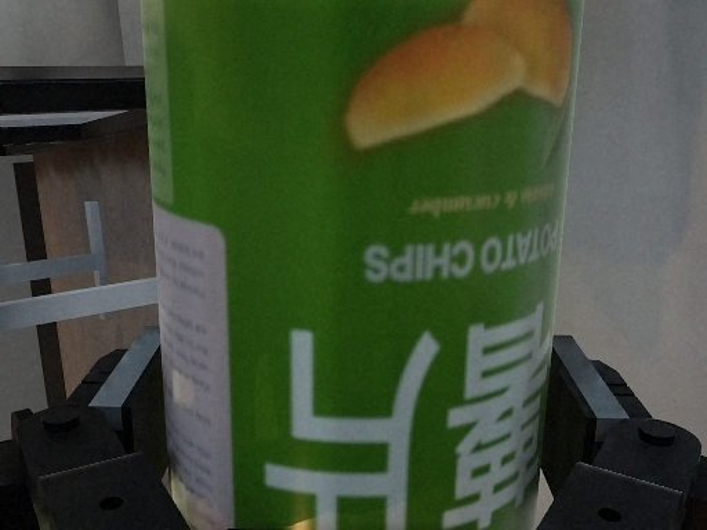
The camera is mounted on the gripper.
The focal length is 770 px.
What's the distance to pixel (240,344) from the camera position? [cm] Leave out the unit. Answer: 10.5
From where this photo was taken, how far away is pixel (253,50)? [cm] Leave out the unit. Answer: 9.3
Estimate the distance between the camera and pixel (46,417). [cm] Leave out the unit. Answer: 10.9
what is distance between pixel (292,362) and pixel (240,344)
[cm] Leave out the unit. Answer: 0.8
How much is the distance from pixel (492,244) to pixel (557,26)? [cm] Leave out the unit. Answer: 3.0
Pixel (492,244) — depth? [cm] Leave out the unit. Answer: 10.2
What's the camera depth reading for pixel (292,362)? [cm] Leave out the unit. Answer: 10.3
